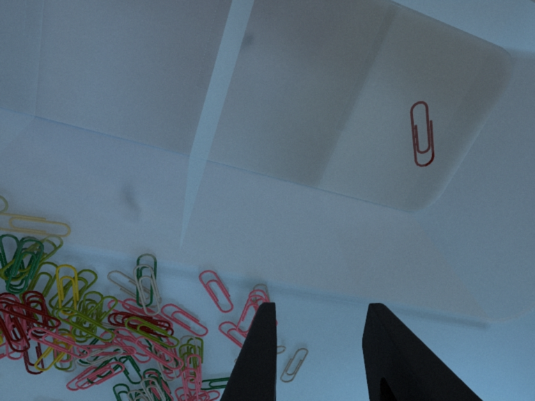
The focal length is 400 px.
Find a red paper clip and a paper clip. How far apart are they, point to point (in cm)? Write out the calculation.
Red paper clip: pixel (33, 321), depth ≈ 17.2 cm
Paper clip: pixel (109, 356), depth ≈ 19.0 cm
Difference in the image plane ≈ 3.4 cm
Depth difference = 19.0 - 17.2 = 1.8 cm
Total distance = sqrt(difference in the image plane^2 + depth difference^2) = sqrt(3.4^2 + 1.8^2) = 3.8 cm
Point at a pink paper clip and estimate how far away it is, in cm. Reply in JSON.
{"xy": [106, 377], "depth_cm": 20.0}
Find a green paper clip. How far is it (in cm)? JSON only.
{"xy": [10, 275], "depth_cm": 15.7}
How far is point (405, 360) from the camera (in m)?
0.07
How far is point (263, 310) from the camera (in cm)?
8.3
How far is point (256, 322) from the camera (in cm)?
7.8
